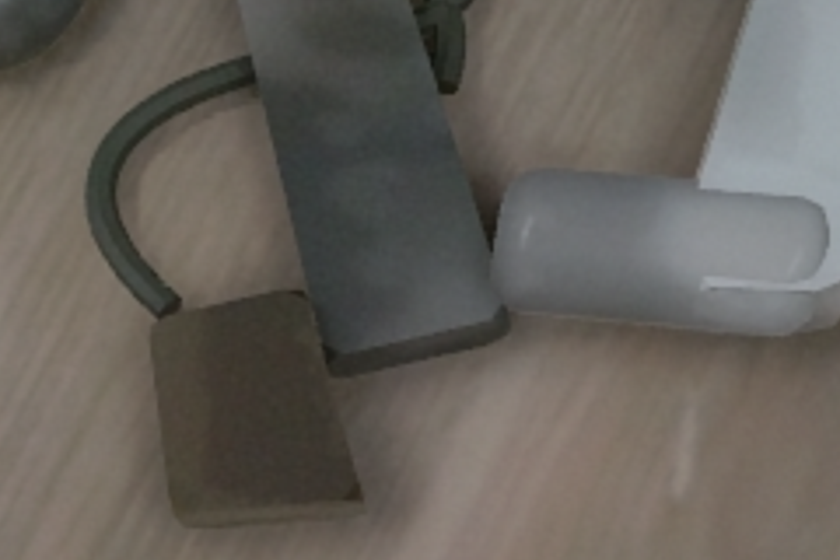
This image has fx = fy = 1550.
Is the breadth of the dark brown block at 229,456 smaller than 2.3 in?
Answer: Yes.
